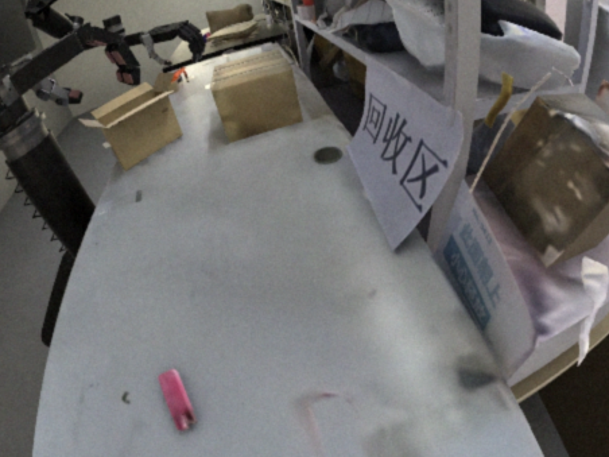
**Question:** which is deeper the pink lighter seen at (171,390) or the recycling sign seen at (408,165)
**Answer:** the recycling sign

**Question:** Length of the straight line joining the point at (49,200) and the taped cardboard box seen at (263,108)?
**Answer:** roughly 64.8 centimeters

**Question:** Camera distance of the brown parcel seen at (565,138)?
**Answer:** roughly 23.9 centimeters

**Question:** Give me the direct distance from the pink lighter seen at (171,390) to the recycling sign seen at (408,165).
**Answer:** roughly 43.4 centimeters

